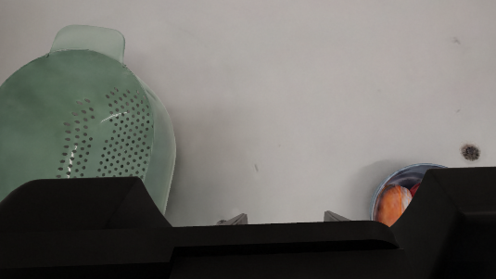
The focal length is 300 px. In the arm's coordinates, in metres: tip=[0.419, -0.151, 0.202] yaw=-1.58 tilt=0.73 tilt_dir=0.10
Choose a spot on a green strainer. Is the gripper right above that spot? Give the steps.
Green strainer: at (38, 130)
Where the gripper would land: (301, 190)
Gap right in the image ≈ -0.295 m
Gap up in the image ≈ 0.076 m
Image right, in the arm's axes = (cos(yaw), sin(yaw)) = (cos(-1.58), sin(-1.58)) = (-0.009, -1.000)
Image up, in the arm's axes = (-sin(yaw), cos(yaw)) = (1.000, -0.009)
Move = gap right * image right + gap up * image up = -0.295 * (-0.009, -1.000) + 0.076 * (1.000, -0.009) = (0.079, 0.294) m
Target = tip + move = (0.419, -0.151) + (0.079, 0.294) = (0.498, 0.143) m
Distance to move = sqrt(0.079^2 + 0.294^2) = 0.304 m
Lined up (within 0.02 m)? 0.304 >= 0.02, so no
